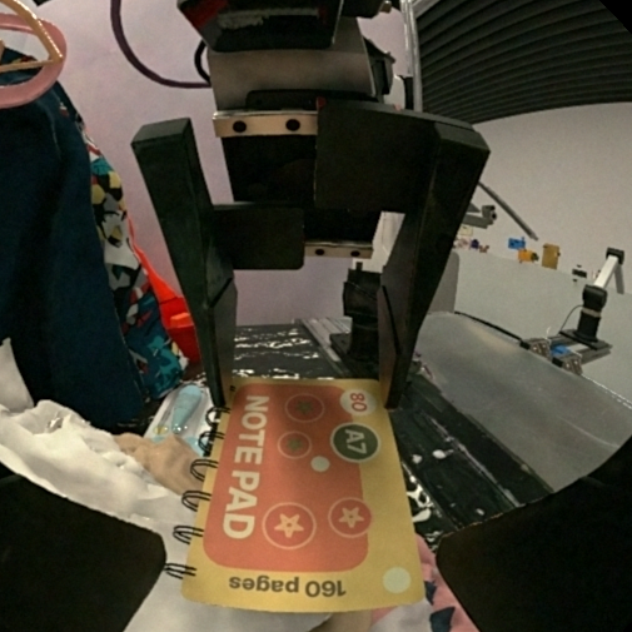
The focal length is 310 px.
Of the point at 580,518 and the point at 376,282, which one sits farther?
the point at 376,282

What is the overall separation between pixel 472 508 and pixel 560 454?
0.17 m

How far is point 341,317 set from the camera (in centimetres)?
78.8

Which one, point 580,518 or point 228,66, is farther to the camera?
point 228,66

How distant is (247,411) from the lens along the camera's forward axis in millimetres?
130

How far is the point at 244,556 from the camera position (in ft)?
0.24

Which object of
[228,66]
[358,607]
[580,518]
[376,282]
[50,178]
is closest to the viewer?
[580,518]

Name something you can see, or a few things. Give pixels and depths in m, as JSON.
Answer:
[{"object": "spiral notepad", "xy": [285, 473], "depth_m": 0.104}, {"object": "pink hanger", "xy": [53, 76], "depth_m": 0.124}]

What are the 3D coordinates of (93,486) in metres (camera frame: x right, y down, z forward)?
(-0.119, 0.092, 0.117)

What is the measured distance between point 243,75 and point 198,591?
0.17 metres

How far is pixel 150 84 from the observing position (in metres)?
0.45

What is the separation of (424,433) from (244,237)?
317mm

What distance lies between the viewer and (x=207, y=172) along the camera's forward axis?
564 mm

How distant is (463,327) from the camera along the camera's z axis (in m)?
0.77

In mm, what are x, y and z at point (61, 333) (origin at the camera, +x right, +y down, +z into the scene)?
(-249, 15, 230)

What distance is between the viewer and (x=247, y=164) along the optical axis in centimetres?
12.9

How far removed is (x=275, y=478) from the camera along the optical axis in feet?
0.33

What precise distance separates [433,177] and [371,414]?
10.1 centimetres
